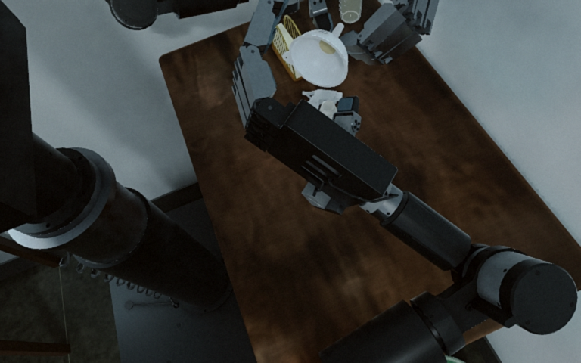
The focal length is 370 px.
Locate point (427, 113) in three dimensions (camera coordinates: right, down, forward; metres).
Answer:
(0.308, -0.153, 0.818)

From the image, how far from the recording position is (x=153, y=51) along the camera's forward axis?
101.6 cm

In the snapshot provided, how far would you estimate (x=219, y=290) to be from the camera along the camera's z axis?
106.2 cm

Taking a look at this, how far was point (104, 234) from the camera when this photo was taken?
0.569 m

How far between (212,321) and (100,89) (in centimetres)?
75.2

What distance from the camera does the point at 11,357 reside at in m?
1.504

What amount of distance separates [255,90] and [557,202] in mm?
640

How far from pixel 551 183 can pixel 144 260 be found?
0.769 metres

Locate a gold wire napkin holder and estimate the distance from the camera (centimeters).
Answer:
[278,54], 93.1 centimeters

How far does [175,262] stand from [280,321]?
0.868ft

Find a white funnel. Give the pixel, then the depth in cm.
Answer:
[330,69], 51.1 cm

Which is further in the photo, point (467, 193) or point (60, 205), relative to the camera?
point (467, 193)

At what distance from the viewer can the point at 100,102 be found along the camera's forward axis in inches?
42.74

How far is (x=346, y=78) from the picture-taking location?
88.8 cm

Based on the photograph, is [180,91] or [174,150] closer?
[180,91]

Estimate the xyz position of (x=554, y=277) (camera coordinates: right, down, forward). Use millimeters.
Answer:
(238, 86, 328)

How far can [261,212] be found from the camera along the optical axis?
759 mm

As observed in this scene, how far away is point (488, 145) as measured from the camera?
76.6 cm

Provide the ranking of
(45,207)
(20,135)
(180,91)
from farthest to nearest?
1. (180,91)
2. (45,207)
3. (20,135)
